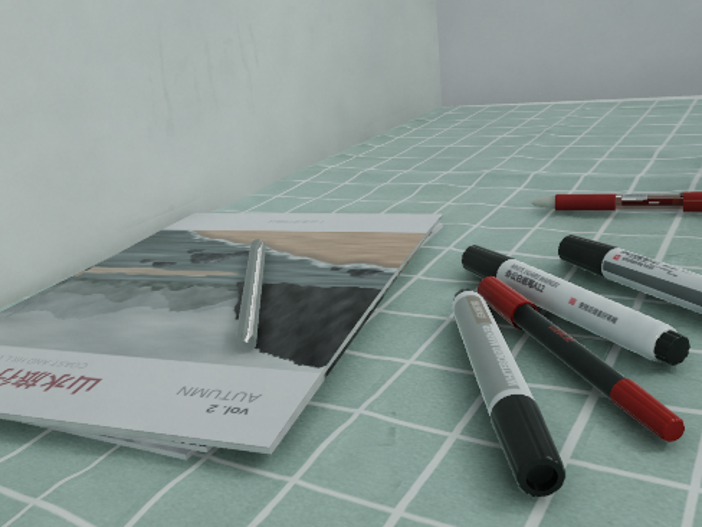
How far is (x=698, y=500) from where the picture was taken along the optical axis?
226 millimetres

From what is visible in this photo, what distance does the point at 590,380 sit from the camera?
0.286 metres

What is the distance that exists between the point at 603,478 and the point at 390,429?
76 millimetres

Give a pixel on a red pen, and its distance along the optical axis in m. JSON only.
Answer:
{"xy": [627, 205], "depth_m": 0.483}

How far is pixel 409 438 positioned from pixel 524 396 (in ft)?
0.145

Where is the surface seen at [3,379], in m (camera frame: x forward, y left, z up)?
(0.325, 0.158, -0.053)

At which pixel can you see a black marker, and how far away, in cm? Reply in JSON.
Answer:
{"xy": [568, 353], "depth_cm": 30.0}

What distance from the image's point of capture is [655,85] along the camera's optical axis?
2.896 ft

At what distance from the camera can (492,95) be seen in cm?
97.1

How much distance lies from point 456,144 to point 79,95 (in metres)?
0.389

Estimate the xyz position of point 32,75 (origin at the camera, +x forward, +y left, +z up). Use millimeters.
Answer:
(454, 201, 118)

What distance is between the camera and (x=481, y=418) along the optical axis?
279 millimetres

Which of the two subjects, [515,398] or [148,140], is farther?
[148,140]

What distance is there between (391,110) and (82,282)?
0.529 metres

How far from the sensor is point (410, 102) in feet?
3.026

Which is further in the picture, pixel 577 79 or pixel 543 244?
pixel 577 79

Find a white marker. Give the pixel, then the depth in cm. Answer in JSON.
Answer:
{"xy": [656, 334], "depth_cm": 29.7}

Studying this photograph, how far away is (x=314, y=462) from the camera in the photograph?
0.848 ft

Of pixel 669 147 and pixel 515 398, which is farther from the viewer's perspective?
pixel 669 147

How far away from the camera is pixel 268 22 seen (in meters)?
0.659
